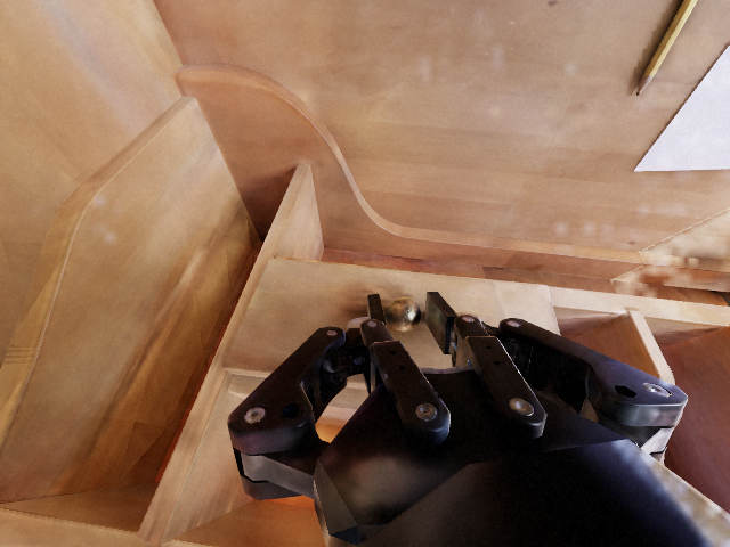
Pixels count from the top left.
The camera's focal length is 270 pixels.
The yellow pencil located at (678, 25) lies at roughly one hundred eighty-four millimetres from the camera.
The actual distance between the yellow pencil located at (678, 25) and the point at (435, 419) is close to three hundred four millimetres.
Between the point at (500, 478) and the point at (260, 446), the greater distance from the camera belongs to the point at (260, 446).
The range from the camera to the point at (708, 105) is two hundred twenty-two millimetres.
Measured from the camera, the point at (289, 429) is seventy-three millimetres away.
